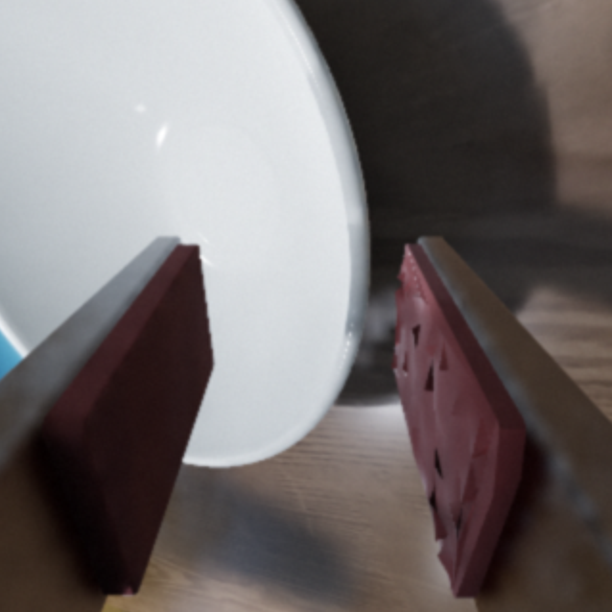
Query: How much distance separates the camera from pixel (x=100, y=210) in mm?
Result: 178 mm
Query: Can you tell me which is farther away, pixel (x=152, y=586) or pixel (x=284, y=518)?
Result: Pixel (x=152, y=586)
Query: Distance from pixel (x=304, y=204) to pixel (x=284, y=518) in mm?
Result: 163 mm
Query: checking depth order, pixel (x=436, y=568) or pixel (x=415, y=114) nearer the camera?
Result: Pixel (x=415, y=114)
Query: At what distance from the camera does pixel (x=304, y=204) appear in mm?
Result: 150 mm
